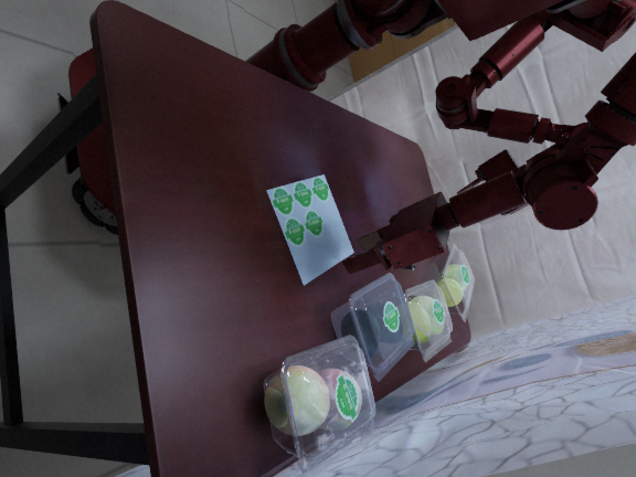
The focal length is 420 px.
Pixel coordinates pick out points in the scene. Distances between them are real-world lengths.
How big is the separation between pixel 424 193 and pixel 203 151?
0.80 metres

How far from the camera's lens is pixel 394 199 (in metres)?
1.02

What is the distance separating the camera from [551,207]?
1.524 feet

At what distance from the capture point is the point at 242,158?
1.998 ft

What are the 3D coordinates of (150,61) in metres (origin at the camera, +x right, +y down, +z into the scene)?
(-0.213, -0.225, 0.516)

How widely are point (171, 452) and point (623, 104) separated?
56.2cm

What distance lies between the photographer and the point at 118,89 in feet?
1.53

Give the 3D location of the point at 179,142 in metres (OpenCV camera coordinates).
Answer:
(-0.177, -0.122, 0.519)

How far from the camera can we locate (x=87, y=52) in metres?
1.03

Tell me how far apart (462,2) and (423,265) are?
0.58m

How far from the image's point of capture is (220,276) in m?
0.52

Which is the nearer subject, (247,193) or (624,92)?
(624,92)

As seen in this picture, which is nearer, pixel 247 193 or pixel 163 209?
pixel 163 209

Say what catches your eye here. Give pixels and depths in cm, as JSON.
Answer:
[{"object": "green round label", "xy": [348, 396], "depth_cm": 52.3}]

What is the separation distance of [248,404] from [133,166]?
1.024ft

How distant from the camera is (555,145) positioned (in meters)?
0.99

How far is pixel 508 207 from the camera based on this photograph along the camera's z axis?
549mm

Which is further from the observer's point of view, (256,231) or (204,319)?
(256,231)
